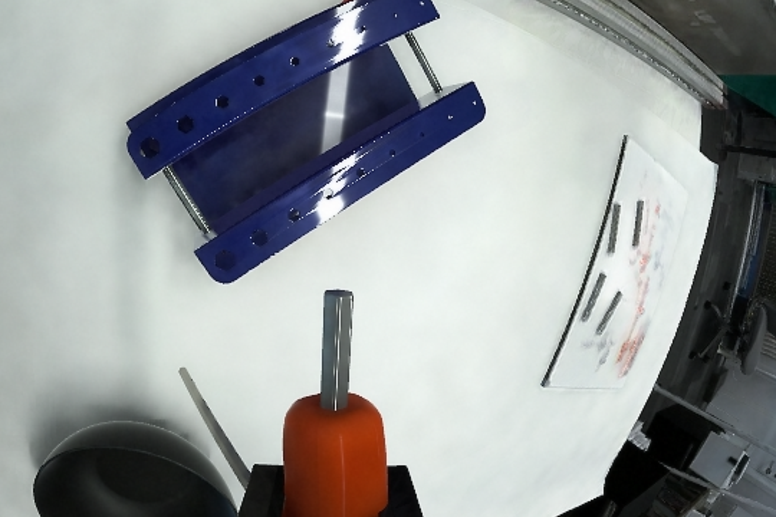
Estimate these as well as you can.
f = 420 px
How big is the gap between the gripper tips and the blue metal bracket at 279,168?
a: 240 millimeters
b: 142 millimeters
a: 240 millimeters
